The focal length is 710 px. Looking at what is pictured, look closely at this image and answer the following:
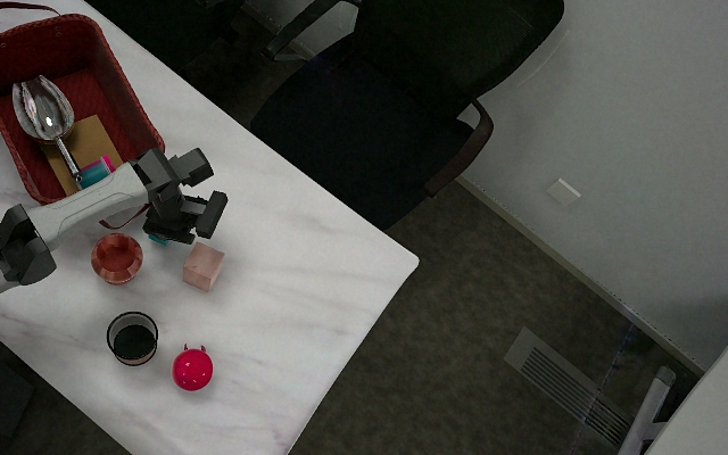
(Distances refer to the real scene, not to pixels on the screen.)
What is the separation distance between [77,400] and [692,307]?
1.86 m

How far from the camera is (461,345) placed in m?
2.36

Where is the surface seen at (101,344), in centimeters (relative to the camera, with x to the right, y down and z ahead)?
(-51.5, 22.9, 140.2)

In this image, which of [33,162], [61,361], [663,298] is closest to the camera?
[61,361]

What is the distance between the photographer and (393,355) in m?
2.29

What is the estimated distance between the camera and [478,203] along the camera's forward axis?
2.56 m

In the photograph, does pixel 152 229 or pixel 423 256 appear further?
pixel 423 256

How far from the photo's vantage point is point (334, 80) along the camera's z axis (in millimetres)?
2080

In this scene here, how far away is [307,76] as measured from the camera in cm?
206.5

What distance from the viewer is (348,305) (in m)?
1.55

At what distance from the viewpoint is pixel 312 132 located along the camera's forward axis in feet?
6.57

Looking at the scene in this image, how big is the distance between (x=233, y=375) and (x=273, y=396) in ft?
0.30

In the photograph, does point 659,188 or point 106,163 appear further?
point 659,188

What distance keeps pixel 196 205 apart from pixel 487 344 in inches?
52.97

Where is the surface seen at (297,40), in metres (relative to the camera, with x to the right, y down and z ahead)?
(-0.236, -0.665, 2.537)

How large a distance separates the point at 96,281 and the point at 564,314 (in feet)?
5.40

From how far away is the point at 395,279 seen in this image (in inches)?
63.12
